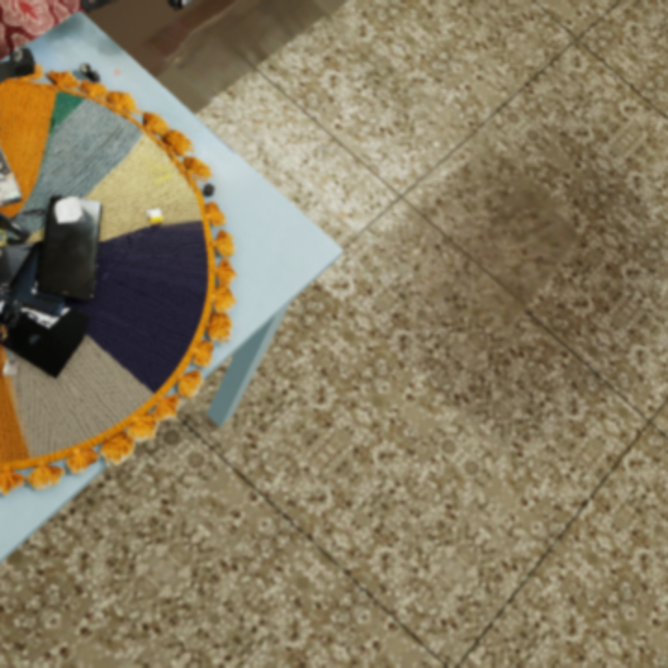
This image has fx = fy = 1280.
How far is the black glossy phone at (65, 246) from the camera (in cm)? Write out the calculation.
True size: about 7.2 cm
Edge pixels: (42, 243), (98, 252)
Size in the image = sqrt((98 - 42)^2 + (252 - 243)^2) = 57 px
Distance from the camera = focal length * true size / size in the image = 1280 * 7.2 / 57 = 161.7 cm
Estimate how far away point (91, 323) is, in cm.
168.1
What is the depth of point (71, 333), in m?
1.660
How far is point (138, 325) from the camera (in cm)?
170.1
